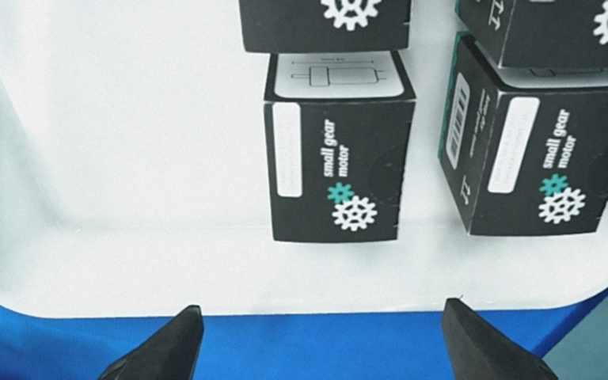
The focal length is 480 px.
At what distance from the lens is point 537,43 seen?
134 mm

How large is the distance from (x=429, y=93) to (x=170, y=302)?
151mm

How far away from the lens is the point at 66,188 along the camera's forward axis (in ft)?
0.769

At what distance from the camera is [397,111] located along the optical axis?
0.147m

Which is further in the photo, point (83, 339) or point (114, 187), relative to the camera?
point (83, 339)

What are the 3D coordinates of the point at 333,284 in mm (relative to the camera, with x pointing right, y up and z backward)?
(14, -45, -229)

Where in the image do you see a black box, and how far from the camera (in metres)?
(309, 121), 0.149 metres

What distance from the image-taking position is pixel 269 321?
0.302 m

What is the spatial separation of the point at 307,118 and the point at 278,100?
0.010m

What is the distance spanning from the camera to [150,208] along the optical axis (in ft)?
0.794

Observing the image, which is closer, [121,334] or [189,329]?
[189,329]

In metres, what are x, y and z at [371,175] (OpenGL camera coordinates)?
(0.023, 0.005, -0.161)

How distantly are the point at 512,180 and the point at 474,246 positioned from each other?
0.082 metres

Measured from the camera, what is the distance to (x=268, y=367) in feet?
1.088

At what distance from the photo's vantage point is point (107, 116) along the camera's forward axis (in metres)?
0.211

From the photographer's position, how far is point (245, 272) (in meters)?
0.234

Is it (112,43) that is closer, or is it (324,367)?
(112,43)

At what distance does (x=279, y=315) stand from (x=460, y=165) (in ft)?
0.526
